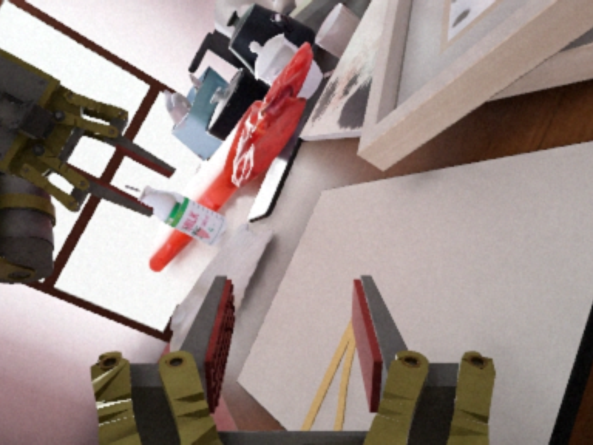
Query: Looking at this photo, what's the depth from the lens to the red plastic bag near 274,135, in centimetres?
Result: Its depth is about 69.8 centimetres.
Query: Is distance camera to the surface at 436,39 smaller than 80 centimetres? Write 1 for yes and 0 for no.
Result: 1
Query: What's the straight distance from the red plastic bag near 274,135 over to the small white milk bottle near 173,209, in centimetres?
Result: About 19.1 centimetres apart.
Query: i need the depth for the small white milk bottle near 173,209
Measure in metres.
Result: 0.743 metres or so.
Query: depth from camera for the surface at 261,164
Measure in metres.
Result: About 0.677 metres from the camera.
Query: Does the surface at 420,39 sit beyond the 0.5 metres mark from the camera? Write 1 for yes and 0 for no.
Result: 0
